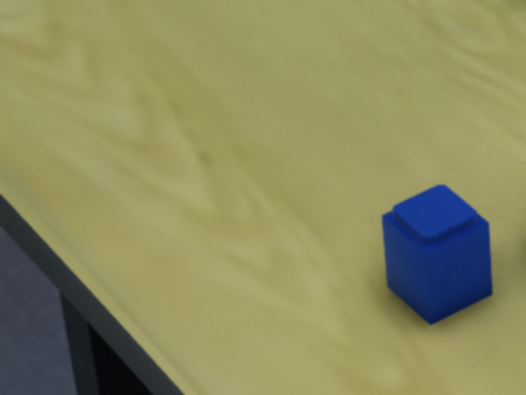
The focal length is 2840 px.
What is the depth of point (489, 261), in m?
1.176
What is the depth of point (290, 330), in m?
1.174
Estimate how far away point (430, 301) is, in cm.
116.6
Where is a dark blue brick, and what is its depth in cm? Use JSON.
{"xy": [451, 235], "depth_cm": 115.8}
